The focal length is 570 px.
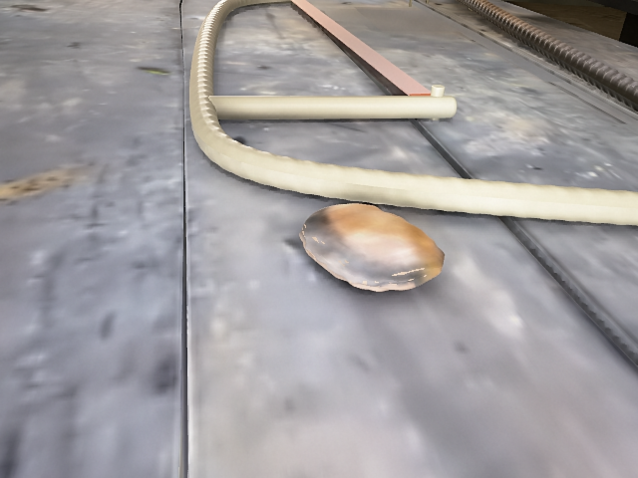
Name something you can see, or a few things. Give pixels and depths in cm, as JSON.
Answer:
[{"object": "long ribbed rod", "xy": [610, 81], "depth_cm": 30.7}]

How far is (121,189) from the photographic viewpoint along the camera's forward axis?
19.6 centimetres

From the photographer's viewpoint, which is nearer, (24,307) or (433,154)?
(24,307)

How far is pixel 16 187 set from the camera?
0.193 m

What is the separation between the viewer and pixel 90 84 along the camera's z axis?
295 mm

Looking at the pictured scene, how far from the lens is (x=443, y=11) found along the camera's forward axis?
0.532 meters

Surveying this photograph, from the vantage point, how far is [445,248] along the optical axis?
17.1cm

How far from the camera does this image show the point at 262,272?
6.13 inches

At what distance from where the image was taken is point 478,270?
162 millimetres

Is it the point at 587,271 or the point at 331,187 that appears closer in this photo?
the point at 587,271

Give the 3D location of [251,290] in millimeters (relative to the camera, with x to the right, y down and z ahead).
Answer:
(-17, 13, 149)

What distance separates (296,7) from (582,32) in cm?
24.6

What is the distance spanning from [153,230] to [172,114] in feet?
0.349

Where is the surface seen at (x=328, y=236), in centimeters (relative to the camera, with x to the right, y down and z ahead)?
(0.3, -0.1, 15.3)

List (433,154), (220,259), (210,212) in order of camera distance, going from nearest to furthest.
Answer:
(220,259)
(210,212)
(433,154)

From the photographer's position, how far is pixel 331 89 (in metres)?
0.303

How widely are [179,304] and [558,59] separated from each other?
1.025ft

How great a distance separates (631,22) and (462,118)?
47.8cm
